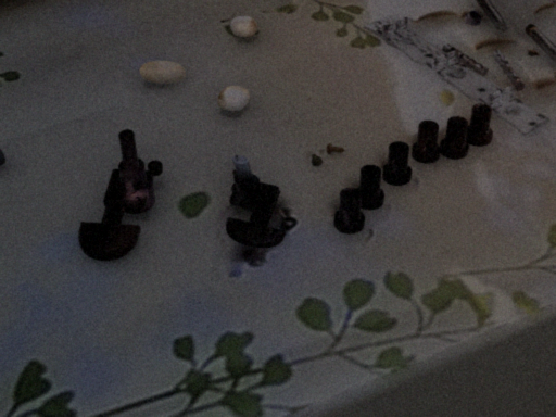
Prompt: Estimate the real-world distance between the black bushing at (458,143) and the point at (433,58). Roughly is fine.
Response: 7 cm

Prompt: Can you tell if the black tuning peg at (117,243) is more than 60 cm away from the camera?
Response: no

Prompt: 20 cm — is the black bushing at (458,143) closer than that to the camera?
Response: no

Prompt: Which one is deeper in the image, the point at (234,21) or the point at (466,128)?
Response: the point at (234,21)

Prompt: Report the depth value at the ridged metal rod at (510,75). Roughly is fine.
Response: 45 cm

